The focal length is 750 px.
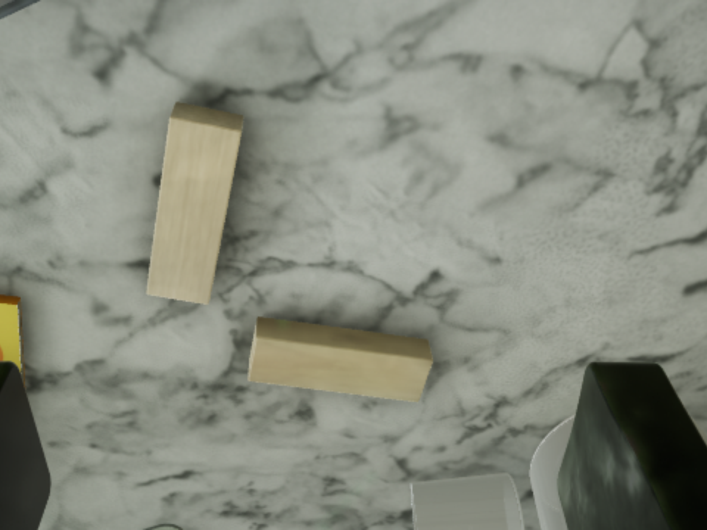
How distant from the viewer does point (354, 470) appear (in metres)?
0.376

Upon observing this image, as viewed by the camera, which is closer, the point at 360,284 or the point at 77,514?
the point at 360,284

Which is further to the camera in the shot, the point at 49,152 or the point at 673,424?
the point at 49,152

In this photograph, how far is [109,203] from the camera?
0.287 metres

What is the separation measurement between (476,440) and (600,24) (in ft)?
0.656

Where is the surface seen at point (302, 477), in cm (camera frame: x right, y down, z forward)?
(-2.5, 10.6, 37.6)

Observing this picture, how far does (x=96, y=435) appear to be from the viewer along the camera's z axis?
13.87 inches

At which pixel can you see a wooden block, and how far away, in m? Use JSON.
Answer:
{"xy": [181, 220], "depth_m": 0.275}

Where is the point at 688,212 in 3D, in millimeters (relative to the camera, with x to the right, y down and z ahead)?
(132, -21, 307)

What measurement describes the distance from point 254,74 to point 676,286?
0.647 feet

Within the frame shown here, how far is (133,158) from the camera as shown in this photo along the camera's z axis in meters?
0.277

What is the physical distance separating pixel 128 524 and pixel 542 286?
0.798ft

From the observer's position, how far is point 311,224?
29.8 centimetres

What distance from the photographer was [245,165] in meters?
0.282

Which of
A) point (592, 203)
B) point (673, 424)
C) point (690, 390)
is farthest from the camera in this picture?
point (690, 390)

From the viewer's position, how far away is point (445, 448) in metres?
0.371

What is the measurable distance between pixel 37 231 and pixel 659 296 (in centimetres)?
25.8

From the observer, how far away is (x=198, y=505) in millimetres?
383
